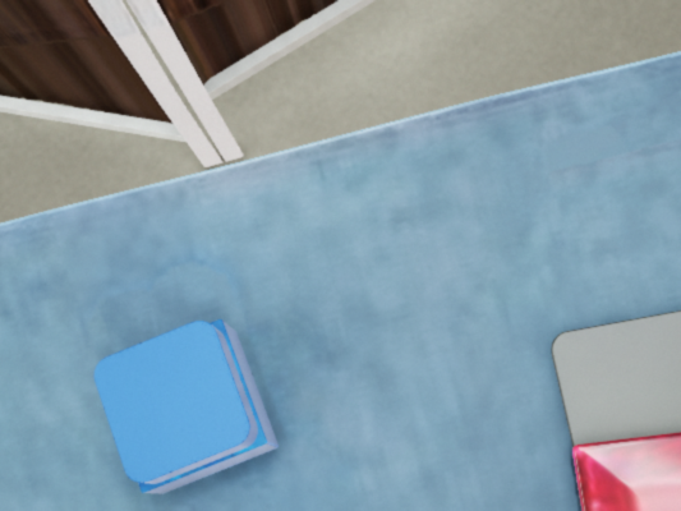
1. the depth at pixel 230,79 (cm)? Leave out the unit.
114.4
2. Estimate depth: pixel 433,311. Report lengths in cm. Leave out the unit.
54.3
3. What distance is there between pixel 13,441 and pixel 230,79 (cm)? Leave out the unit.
65.9
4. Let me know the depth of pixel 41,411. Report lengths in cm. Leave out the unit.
55.0
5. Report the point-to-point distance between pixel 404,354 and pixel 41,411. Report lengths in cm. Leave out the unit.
18.4
